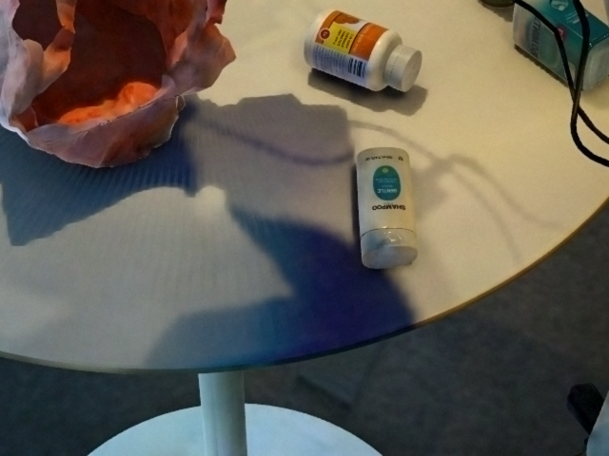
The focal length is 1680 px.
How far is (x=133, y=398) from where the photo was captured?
8.484ft

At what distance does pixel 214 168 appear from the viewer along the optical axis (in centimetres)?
144.1

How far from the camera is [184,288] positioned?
134.9cm

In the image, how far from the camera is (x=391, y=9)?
1582 mm

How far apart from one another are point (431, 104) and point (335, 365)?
46.80 inches

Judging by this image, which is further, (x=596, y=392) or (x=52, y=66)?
(x=596, y=392)

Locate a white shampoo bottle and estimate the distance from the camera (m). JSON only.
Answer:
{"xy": [383, 188], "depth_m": 1.382}

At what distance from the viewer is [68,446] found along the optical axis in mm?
2524

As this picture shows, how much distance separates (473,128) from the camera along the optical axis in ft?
4.825

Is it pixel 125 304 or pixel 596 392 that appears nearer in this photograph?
pixel 125 304

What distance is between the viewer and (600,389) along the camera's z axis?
102.72 inches

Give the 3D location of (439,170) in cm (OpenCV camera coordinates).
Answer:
(11.5, -4.9, 143.6)

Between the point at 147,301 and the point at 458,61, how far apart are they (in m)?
0.388

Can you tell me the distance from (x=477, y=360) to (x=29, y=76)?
4.700 feet

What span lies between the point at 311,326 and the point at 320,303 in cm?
2.4

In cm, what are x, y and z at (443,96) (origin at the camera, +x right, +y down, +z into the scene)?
(12.4, -11.8, 149.9)

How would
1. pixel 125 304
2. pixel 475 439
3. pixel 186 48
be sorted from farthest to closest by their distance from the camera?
pixel 475 439, pixel 186 48, pixel 125 304

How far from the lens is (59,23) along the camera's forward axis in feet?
5.069
